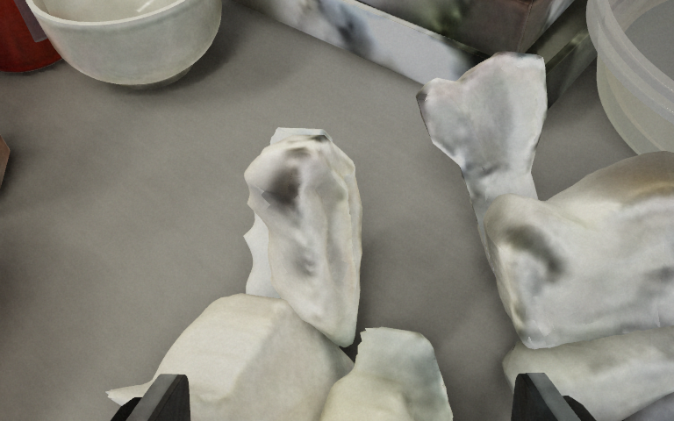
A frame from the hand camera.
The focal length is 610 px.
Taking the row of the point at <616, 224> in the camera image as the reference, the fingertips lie below it.
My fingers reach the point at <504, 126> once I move 7.7 cm right, 7.1 cm up and 13.5 cm forward.
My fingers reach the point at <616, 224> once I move 11.3 cm right, 3.0 cm up and 8.7 cm forward.
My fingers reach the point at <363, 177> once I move 1.2 cm right, 3.9 cm up and 20.9 cm forward.
